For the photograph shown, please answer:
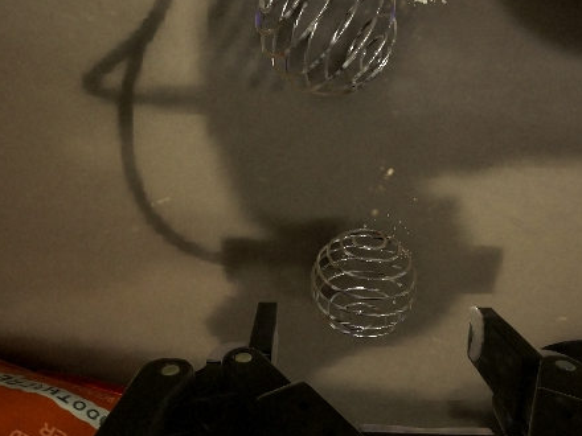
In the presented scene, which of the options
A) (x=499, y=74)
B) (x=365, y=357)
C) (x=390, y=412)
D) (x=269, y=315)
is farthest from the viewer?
(x=390, y=412)

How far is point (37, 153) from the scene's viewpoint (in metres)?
0.220

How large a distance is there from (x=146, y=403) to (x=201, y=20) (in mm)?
161

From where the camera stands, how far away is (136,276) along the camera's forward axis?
9.90 inches

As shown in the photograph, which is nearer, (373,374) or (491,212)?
(491,212)

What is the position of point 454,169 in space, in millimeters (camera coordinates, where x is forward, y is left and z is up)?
(207, -84, 25)

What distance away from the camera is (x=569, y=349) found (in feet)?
0.803

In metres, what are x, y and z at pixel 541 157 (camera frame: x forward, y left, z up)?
(0.201, -0.126, 0.030)

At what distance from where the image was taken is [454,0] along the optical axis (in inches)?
6.84

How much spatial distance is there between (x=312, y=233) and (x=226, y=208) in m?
0.050

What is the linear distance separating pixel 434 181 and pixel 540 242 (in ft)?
0.235

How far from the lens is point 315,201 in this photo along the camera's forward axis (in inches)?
8.69

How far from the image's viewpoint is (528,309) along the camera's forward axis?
24.2 cm

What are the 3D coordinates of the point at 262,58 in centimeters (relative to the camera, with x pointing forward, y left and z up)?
(19.0, 1.3, 7.5)

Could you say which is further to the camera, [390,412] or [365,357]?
[390,412]

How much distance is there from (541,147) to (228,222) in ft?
0.548

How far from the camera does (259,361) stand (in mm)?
109

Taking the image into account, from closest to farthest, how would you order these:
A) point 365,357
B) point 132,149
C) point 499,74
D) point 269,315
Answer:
point 269,315 → point 499,74 → point 132,149 → point 365,357

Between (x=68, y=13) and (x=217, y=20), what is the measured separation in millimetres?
69

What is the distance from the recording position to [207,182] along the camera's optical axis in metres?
0.221

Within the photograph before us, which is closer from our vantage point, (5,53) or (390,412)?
(5,53)

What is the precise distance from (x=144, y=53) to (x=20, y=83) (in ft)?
0.218

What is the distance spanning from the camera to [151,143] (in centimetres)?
21.3
